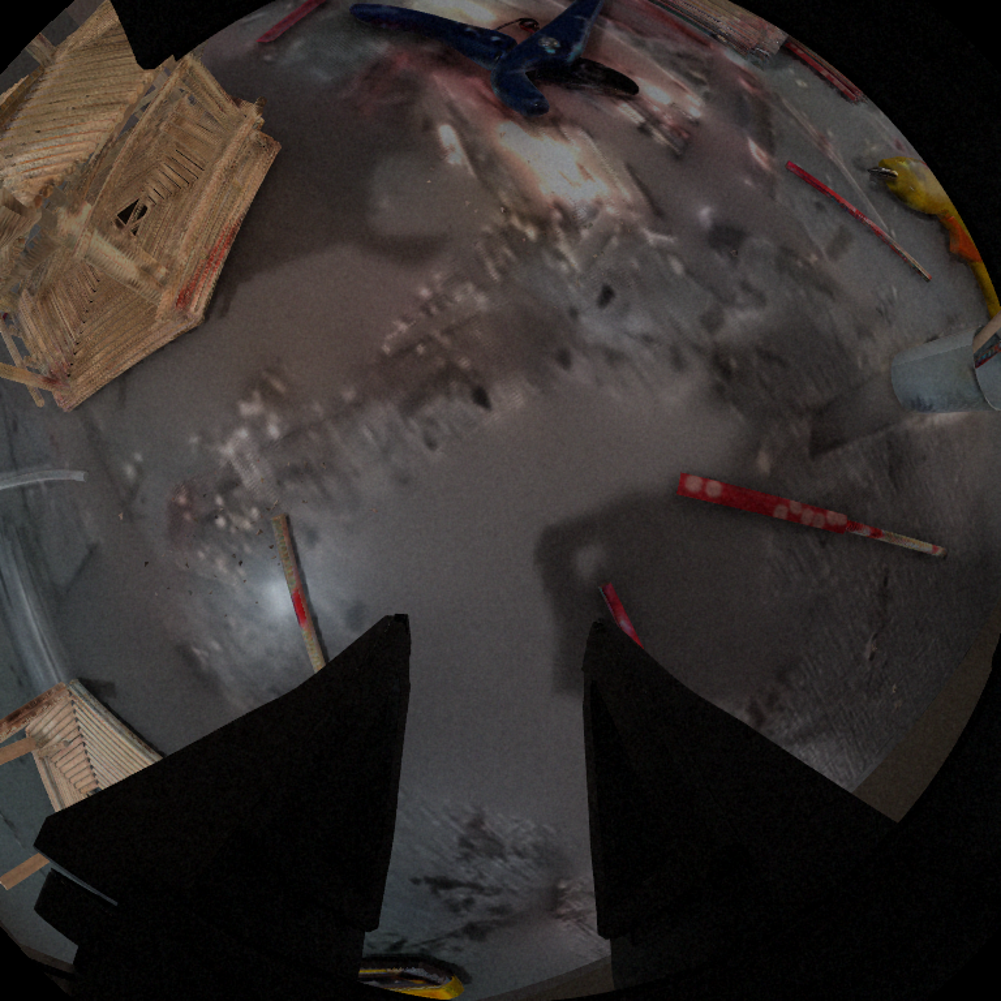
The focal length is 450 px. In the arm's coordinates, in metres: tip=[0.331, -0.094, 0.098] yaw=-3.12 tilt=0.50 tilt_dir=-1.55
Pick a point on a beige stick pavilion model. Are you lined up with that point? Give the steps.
Beige stick pavilion model: at (207, 219)
Spot straight below the gripper: (499, 588)
Error right in the image ≈ -0.131 m
Error up in the image ≈ 0.152 m
Image right, in the arm's axes = (cos(yaw), sin(yaw)) = (cos(-3.12), sin(-3.12)) = (-1.000, -0.022)
Image up, in the arm's axes = (-sin(yaw), cos(yaw)) = (0.022, -1.000)
Move = error right × image right + error up × image up = -0.131 × (-1.000, -0.022) + 0.152 × (0.022, -1.000) = (0.134, -0.149) m
Target = tip + move = (0.331, -0.094) + (0.134, -0.149) = (0.465, -0.243) m
Distance to move = √(0.134² + (-0.149)²) = 0.200 m
Lined up (within 0.02 m)? 0.200 ≥ 0.02, so no
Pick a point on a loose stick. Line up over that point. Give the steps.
Loose stick: at (305, 631)
Spot straight below the gripper: (499, 588)
Error right in the image ≈ -0.072 m
Error up in the image ≈ -0.019 m
Image right, in the arm's axes = (cos(yaw), sin(yaw)) = (cos(-3.12), sin(-3.12)) = (-1.000, -0.022)
Image up, in the arm's axes = (-sin(yaw), cos(yaw)) = (0.022, -1.000)
Move = error right × image right + error up × image up = -0.072 × (-1.000, -0.022) + (-0.019) × (0.022, -1.000) = (0.072, 0.021) m
Target = tip + move = (0.331, -0.094) + (0.072, 0.021) = (0.403, -0.073) m
Distance to move = √(0.072² + 0.021²) = 0.075 m
Lined up to begin with (within 0.02 m)? 0.075 ≥ 0.02, so no
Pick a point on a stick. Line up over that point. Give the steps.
Stick: at (850, 210)
Spot straight below the gripper: (499, 588)
Error right in the image ≈ 0.185 m
Error up in the image ≈ 0.193 m
Image right, in the arm's axes = (cos(yaw), sin(yaw)) = (cos(-3.12), sin(-3.12)) = (-1.000, -0.022)
Image up, in the arm's axes = (-sin(yaw), cos(yaw)) = (0.022, -1.000)
Move = error right × image right + error up × image up = 0.185 × (-1.000, -0.022) + 0.193 × (0.022, -1.000) = (-0.181, -0.197) m
Target = tip + move = (0.331, -0.094) + (-0.181, -0.197) = (0.150, -0.291) m
Distance to move = √((-0.181)² + (-0.197)²) = 0.268 m
Lined up to begin with (within 0.02 m)? 0.268 ≥ 0.02, so no
